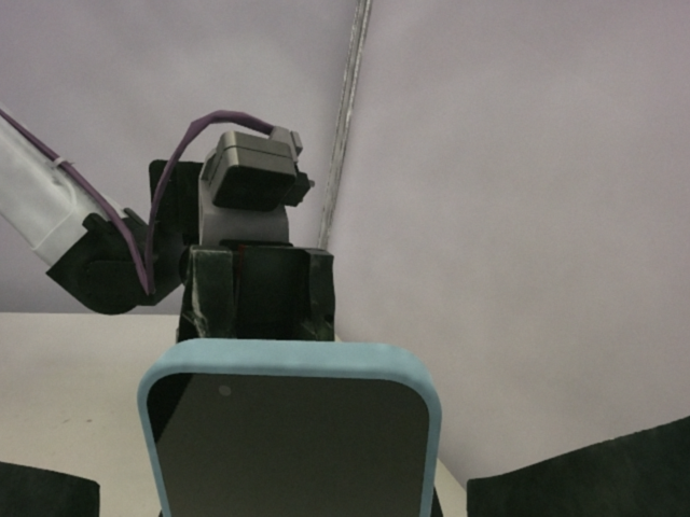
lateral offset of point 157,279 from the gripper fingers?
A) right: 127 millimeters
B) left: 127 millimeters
B
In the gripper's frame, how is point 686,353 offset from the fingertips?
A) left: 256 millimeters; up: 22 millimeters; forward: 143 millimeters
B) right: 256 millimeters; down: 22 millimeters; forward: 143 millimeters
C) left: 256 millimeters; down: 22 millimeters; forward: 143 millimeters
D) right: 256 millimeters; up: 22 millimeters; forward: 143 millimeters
B
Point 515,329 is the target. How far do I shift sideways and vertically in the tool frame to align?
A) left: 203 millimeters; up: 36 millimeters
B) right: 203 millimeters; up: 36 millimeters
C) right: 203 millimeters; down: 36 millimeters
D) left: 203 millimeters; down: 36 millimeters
C
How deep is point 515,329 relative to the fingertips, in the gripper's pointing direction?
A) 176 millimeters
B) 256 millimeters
B
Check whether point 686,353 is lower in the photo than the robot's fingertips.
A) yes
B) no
B
